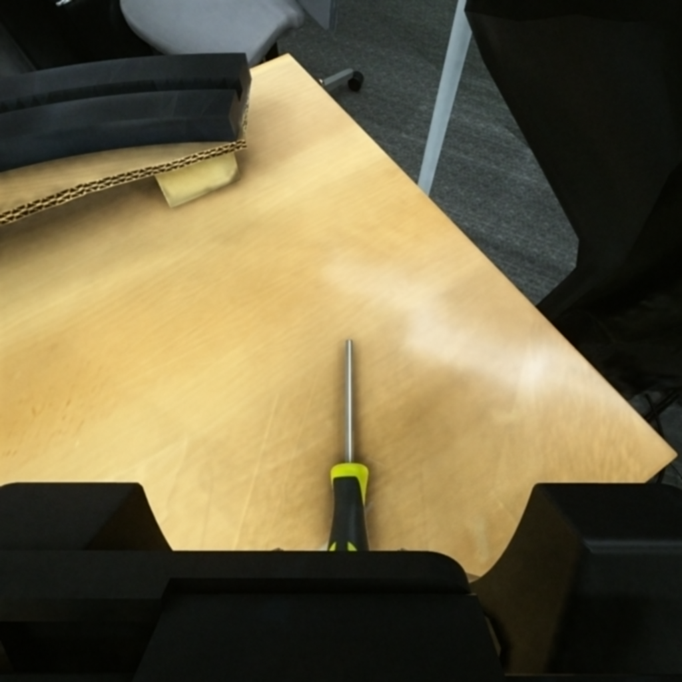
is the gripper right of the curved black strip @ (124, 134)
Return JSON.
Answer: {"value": true}
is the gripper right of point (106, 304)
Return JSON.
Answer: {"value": true}
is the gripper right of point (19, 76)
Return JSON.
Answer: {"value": true}
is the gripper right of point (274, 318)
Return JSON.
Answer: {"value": true}
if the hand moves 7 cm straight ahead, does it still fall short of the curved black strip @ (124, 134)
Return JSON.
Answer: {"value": true}
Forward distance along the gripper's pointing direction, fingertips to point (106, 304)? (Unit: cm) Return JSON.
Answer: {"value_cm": 15.1}
